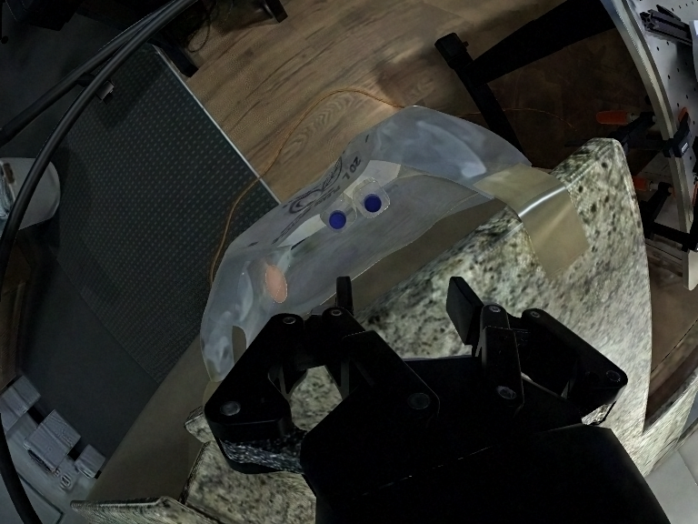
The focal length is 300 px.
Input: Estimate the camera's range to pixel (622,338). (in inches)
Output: 8.6in
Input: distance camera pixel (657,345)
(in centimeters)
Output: 40.9cm
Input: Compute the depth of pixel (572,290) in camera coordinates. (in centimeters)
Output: 19.8cm
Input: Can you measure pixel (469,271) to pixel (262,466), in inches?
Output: 6.7in
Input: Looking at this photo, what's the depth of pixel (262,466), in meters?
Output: 0.072m
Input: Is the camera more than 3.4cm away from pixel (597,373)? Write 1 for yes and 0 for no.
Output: 1
